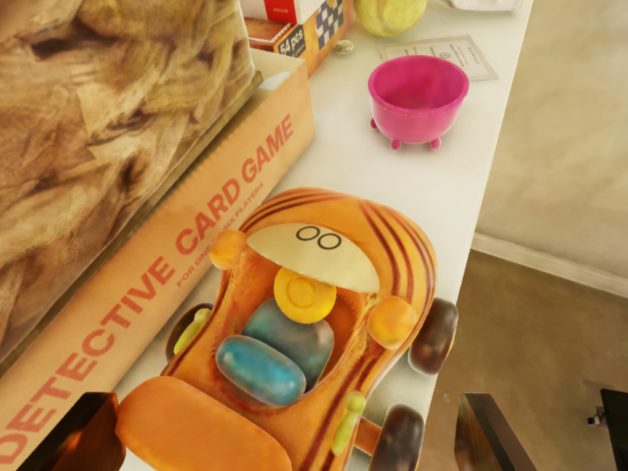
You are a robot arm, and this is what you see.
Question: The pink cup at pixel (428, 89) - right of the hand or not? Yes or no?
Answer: yes

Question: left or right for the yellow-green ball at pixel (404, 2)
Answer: right

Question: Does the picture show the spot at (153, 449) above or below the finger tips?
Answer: below

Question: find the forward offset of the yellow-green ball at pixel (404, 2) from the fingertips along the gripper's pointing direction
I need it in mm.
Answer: approx. 210mm

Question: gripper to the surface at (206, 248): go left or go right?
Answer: left

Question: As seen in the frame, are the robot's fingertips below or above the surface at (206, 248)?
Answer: below

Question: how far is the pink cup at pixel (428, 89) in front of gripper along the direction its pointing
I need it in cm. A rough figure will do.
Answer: approx. 16cm

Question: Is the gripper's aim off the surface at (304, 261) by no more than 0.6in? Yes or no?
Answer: no

